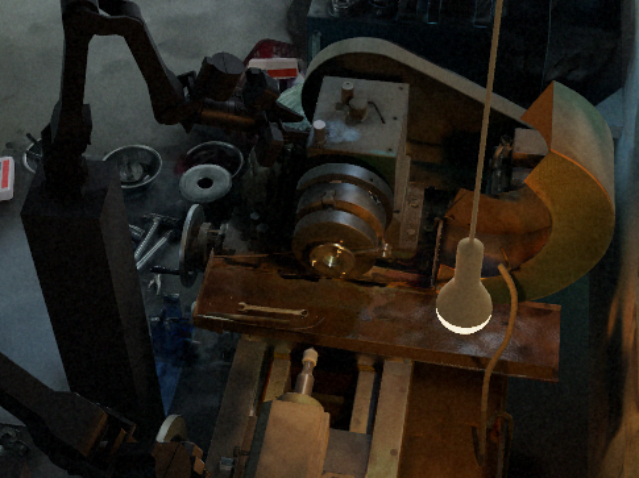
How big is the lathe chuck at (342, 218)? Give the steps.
True size ≈ 20.2 cm
Endpoints: (340, 279), (344, 163)
Size in the image = √((344 − 340)² + (279 − 163)²) = 116 px
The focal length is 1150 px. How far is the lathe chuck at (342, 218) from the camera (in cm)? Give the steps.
Depth = focal length × true size ÷ size in the image = 1150 × 20.2 ÷ 116 = 200.3 cm
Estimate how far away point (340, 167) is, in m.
1.986
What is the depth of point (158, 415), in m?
2.547
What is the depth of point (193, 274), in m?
2.344
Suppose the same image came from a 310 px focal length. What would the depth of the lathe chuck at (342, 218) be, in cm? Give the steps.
Depth = focal length × true size ÷ size in the image = 310 × 20.2 ÷ 116 = 54.0 cm
